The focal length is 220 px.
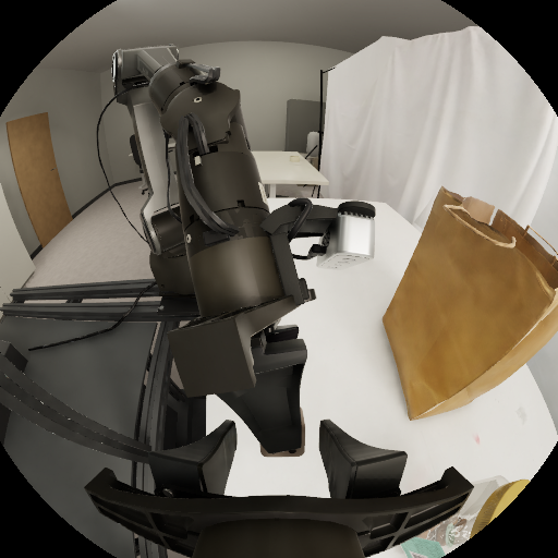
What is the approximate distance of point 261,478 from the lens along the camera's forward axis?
0.19m

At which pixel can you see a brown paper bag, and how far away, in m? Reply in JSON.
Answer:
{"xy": [458, 326], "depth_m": 0.192}

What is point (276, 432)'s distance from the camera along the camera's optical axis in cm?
10.8

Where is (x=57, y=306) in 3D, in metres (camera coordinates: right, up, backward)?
(-0.559, -0.070, -0.358)

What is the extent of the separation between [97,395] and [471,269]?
566mm

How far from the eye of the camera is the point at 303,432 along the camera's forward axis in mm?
115

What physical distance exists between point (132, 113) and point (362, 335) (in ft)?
1.77

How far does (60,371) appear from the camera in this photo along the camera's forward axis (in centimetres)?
26.3

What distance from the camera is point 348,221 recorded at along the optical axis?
11.2cm

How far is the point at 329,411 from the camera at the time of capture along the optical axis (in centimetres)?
26.7

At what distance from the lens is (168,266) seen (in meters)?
0.34

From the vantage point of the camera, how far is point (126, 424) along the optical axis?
231mm

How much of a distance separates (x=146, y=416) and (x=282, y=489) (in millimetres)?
224

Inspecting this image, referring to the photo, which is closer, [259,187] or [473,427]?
[259,187]

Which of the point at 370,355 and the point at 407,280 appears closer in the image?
the point at 407,280

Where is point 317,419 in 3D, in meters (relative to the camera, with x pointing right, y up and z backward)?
(0.053, -0.191, -0.259)

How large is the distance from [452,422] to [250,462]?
0.32 metres

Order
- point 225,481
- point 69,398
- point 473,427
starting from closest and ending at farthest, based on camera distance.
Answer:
point 225,481
point 473,427
point 69,398
